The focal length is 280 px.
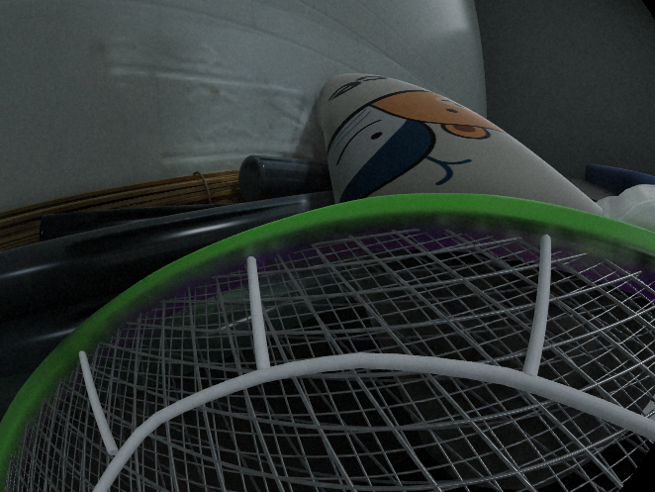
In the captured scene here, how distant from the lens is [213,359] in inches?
4.67

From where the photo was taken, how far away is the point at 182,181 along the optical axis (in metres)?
0.187

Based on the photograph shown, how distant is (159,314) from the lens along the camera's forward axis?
0.076 metres

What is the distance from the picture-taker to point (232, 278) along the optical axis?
0.080 metres

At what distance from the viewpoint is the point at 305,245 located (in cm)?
7.7

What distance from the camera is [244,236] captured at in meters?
0.084

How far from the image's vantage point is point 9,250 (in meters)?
0.069

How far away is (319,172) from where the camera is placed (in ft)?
0.718

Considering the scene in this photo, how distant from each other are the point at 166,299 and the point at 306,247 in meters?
0.047

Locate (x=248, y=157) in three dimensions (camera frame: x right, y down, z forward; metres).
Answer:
(-0.056, -0.063, 0.188)

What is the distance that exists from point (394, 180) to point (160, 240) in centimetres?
10.9

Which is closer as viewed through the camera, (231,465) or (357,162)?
(231,465)

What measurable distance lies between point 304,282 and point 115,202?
5.30 inches

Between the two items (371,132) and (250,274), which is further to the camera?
(371,132)

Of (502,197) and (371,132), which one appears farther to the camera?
(371,132)

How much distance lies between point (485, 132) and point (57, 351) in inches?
7.94

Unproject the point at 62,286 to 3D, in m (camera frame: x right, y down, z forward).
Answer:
(-0.115, 0.020, 0.082)
